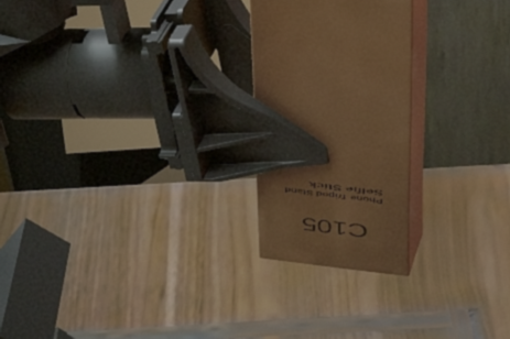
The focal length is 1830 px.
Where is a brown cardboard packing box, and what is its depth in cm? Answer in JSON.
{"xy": [361, 4], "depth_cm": 105.9}
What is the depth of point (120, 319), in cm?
150.1
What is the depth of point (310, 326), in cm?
149.2
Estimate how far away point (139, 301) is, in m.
1.521
